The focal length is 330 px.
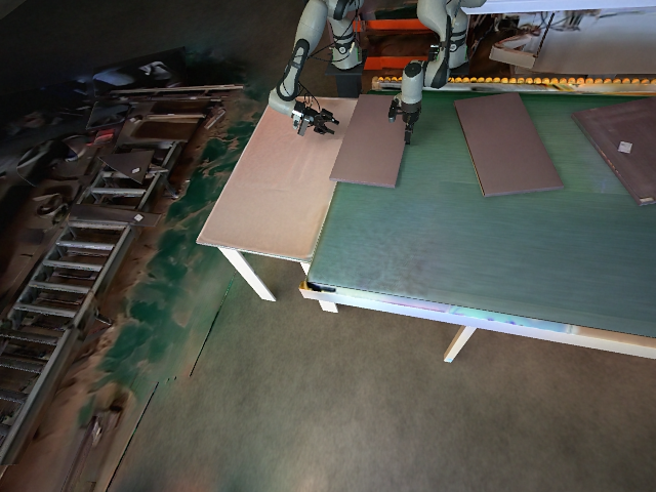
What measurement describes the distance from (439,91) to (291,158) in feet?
2.809

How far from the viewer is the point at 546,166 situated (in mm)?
1384

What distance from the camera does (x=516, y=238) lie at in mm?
1264

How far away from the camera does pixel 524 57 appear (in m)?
2.352

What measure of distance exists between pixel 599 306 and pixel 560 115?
37.13 inches

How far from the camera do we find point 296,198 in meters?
1.597

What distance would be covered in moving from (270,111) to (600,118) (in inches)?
64.75

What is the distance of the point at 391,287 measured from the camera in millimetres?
1240

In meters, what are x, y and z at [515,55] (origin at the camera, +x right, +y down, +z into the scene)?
(1.337, -1.359, 2.378)

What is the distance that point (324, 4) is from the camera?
1405 millimetres

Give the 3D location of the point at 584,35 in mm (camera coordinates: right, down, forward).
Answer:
(1842, -1511, 2388)

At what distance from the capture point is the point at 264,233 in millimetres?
1520

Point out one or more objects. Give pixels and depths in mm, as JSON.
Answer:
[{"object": "brown panel", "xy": [509, 165], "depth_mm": 1416}]

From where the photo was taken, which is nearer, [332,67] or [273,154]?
[273,154]

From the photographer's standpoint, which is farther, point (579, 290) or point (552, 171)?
point (552, 171)

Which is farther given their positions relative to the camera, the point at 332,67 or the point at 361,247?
the point at 332,67

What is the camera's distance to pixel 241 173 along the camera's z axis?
5.714 feet

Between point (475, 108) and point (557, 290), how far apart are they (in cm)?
96.0
